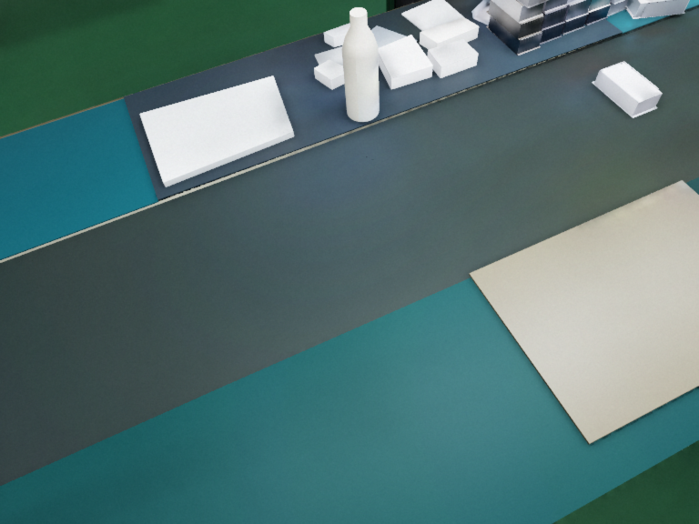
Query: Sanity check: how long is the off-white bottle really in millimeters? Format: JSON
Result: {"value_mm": 189}
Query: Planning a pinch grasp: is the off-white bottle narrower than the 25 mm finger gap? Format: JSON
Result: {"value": false}
